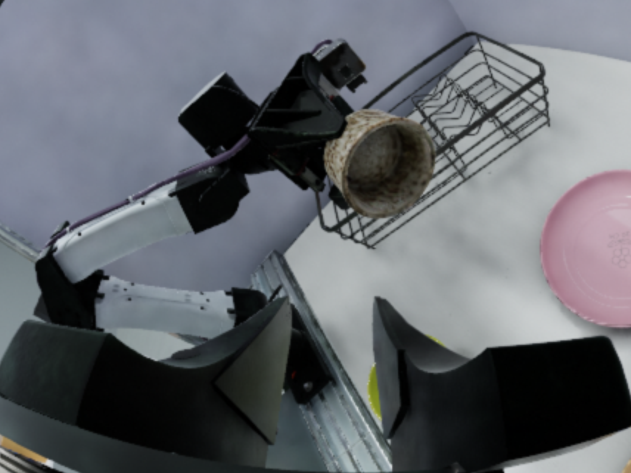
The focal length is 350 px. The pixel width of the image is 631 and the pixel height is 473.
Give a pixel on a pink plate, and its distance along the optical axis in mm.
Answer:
(625, 260), 282 mm

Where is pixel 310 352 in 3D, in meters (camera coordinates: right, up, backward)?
(-0.010, -0.186, -0.542)

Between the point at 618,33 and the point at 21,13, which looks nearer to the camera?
the point at 618,33

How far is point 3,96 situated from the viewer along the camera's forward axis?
1.521 ft

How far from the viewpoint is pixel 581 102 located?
0.422 metres

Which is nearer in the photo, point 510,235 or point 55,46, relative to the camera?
point 510,235

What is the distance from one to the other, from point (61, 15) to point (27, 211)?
0.404m

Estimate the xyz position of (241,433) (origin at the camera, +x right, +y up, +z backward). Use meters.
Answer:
(-0.021, -0.053, -0.084)

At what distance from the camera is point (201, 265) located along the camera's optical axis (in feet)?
2.592

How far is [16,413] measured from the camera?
0.092 ft

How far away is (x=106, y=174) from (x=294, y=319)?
0.472m

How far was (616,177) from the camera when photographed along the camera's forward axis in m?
0.315

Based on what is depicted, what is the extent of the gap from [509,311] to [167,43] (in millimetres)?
700

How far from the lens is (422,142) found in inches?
8.94

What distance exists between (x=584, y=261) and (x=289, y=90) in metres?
0.366

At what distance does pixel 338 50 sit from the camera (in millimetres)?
320

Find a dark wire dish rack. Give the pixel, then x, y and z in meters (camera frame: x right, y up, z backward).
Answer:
(447, 145), at (0.170, 0.121, -0.427)

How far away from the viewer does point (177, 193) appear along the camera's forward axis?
359mm

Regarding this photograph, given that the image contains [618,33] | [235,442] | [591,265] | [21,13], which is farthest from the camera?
[21,13]
